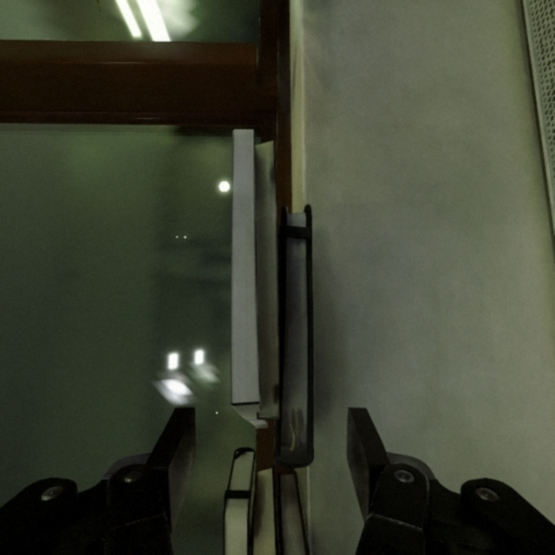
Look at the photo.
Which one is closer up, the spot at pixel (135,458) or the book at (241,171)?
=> Should be the spot at pixel (135,458).
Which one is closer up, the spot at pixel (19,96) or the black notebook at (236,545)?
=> Should be the black notebook at (236,545).
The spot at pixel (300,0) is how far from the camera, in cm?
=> Looks like 31.8 cm.
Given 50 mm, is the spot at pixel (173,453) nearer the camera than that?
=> No.
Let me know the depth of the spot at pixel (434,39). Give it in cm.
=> 30.9 cm from the camera.
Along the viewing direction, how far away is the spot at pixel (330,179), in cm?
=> That's 28.8 cm.
